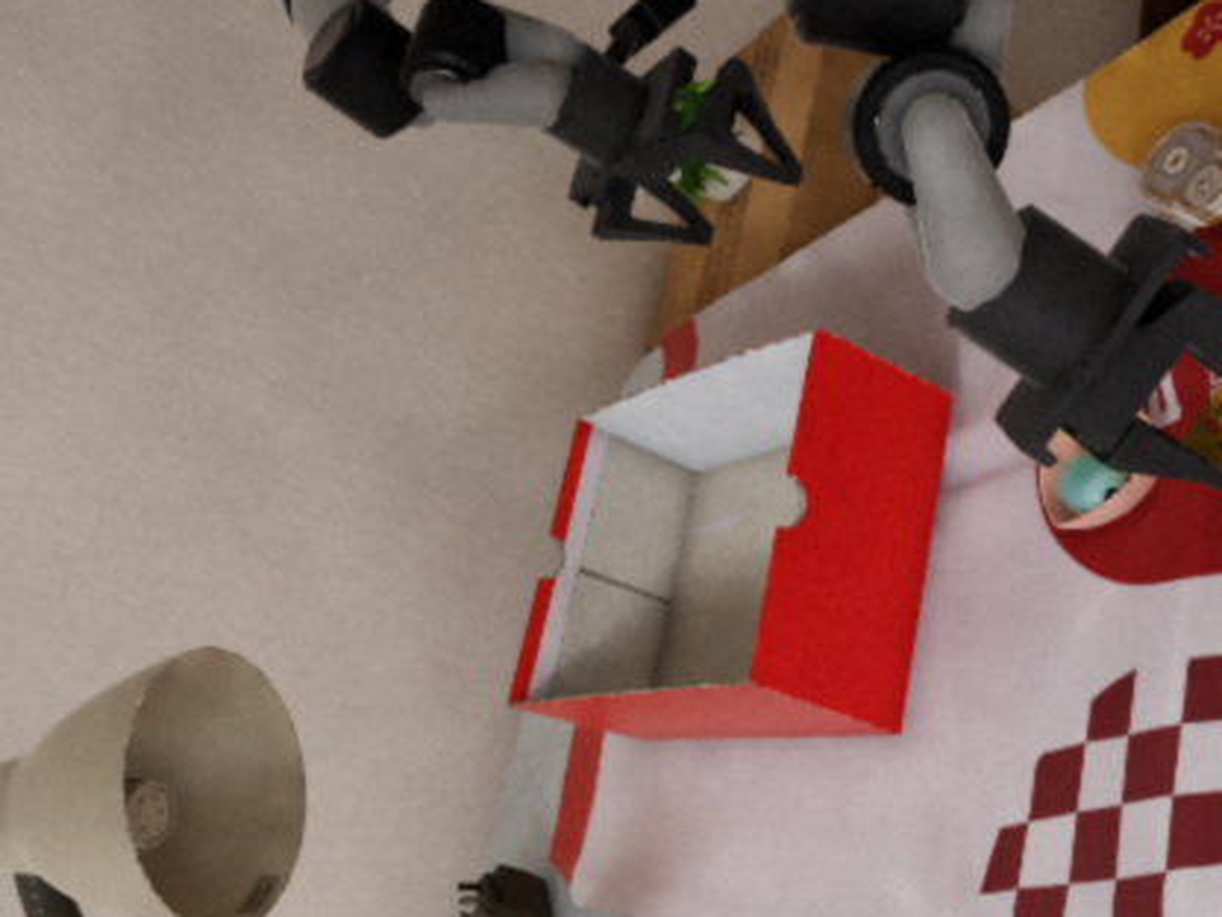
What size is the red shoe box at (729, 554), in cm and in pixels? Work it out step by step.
Physical size ≈ 23.2 cm
Endpoints: (701, 737), (762, 347)
Size in the image = √((762 - 701)² + (737 - 347)²) = 395 px
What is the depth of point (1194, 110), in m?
0.863
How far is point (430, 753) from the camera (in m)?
1.225
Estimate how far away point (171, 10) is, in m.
1.252
